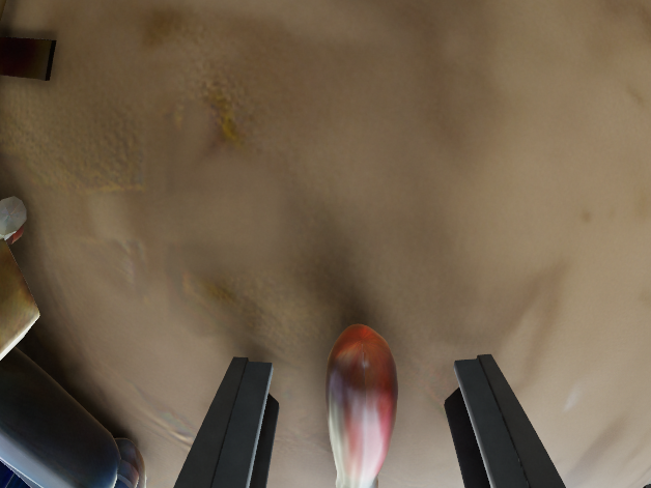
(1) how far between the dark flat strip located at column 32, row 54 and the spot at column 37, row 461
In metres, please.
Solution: Approximately 0.129 meters.
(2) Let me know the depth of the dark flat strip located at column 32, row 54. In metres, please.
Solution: 0.073 meters.
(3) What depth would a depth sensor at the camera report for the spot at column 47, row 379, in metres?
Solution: Approximately 0.109 meters.
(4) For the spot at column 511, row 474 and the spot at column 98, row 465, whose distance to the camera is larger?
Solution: The spot at column 98, row 465 is the more distant one.
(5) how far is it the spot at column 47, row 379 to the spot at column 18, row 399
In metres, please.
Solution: Close to 0.019 meters.
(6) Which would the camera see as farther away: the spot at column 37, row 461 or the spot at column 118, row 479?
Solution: Farther: the spot at column 118, row 479
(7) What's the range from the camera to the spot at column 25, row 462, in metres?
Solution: The depth is 0.088 meters.
